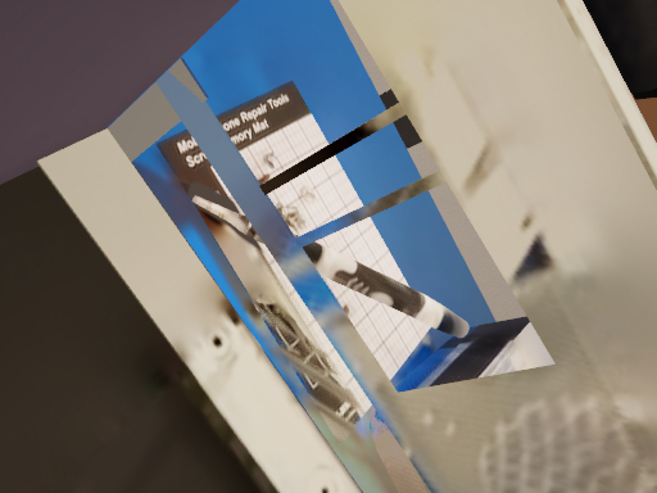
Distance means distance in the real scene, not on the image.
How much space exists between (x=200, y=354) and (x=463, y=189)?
0.111 m

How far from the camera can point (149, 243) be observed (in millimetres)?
217

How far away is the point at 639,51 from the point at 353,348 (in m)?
0.223

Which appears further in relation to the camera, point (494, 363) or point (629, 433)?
point (494, 363)

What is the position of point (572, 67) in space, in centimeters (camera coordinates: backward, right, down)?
(-13.1, 5.1, -3.7)

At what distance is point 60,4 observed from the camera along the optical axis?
9.9 centimetres

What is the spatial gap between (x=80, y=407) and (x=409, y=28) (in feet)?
0.483

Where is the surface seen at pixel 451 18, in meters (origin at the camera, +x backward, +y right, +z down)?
(-0.139, 0.027, -0.050)

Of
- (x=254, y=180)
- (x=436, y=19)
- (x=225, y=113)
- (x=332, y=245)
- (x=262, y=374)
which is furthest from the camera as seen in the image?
(x=332, y=245)

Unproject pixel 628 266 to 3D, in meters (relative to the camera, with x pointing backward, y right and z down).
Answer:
(-0.147, 0.070, 0.005)

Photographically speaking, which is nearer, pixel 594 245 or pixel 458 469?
pixel 594 245

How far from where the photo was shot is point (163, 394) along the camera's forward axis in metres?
0.215

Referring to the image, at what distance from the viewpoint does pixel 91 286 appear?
0.209m

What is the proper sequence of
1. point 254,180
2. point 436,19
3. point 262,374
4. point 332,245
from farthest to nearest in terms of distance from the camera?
point 332,245 > point 262,374 > point 254,180 > point 436,19

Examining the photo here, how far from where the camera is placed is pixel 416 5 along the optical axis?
142 millimetres

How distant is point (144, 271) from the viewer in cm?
21.2

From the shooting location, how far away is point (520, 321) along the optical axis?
1.033 ft

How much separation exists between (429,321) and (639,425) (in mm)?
157

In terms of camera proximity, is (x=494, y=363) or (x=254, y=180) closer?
(x=254, y=180)

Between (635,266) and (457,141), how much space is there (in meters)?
0.050

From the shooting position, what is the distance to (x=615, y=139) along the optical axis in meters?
0.134

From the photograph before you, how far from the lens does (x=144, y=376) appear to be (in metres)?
0.212
